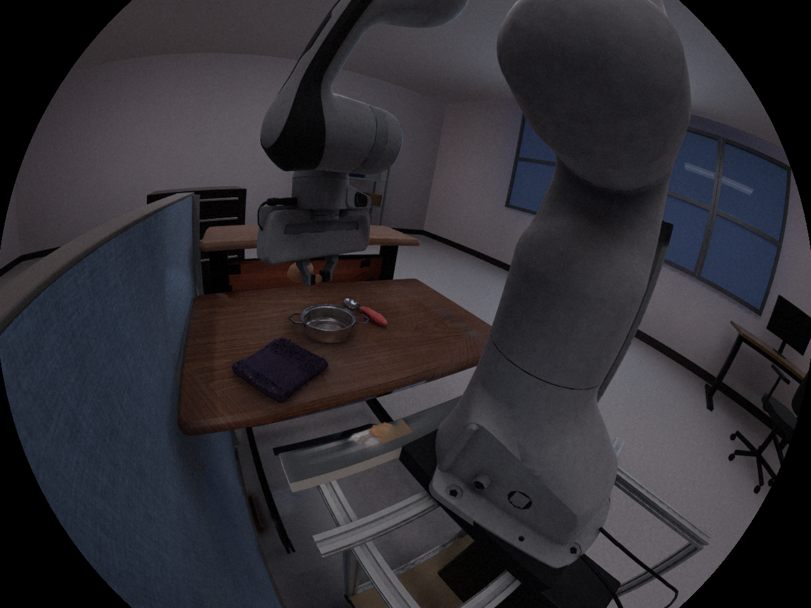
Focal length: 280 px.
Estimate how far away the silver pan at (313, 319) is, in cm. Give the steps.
Physical size ~ 13.0 cm
Edge pixels: (293, 323), (366, 323)
Size in pixels = 366 - 293 = 73 px
Distance from the camera = focal length * physical size / size in pixels = 280 * 13.0 / 73 = 49.9 cm
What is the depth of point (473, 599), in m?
0.133
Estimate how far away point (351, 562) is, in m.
0.219
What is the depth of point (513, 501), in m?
0.186
